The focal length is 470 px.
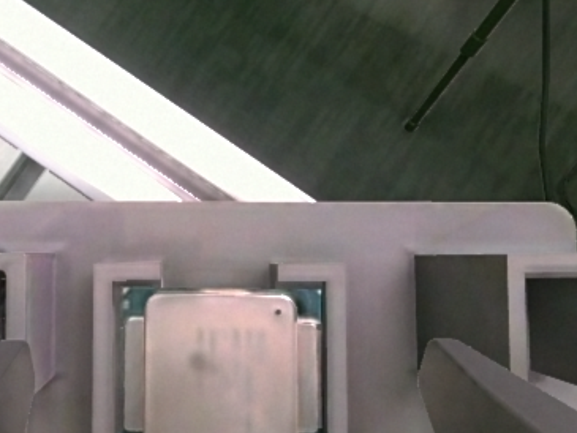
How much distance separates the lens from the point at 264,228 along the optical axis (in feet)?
0.45

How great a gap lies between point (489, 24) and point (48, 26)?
32.24 inches

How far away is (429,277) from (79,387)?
3.96 inches

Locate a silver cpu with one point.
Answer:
[234,364]

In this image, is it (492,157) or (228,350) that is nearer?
(228,350)

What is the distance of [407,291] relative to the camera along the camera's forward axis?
0.14m

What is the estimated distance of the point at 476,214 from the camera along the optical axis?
0.15 metres

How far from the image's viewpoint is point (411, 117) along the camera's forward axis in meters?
1.03

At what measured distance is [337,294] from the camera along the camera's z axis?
12.5 centimetres

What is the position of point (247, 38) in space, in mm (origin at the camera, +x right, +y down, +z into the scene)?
(-96, -373, 1009)

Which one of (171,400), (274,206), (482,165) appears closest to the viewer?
(171,400)

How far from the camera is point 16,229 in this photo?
0.397ft

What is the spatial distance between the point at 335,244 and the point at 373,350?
3.2 centimetres

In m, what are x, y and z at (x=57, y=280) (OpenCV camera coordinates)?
(-0.066, 0.018, 0.122)

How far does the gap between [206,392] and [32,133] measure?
0.09 metres

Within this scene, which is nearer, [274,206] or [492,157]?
[274,206]

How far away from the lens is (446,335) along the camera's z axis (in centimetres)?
12.8

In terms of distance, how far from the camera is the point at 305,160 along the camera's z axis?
1014 mm
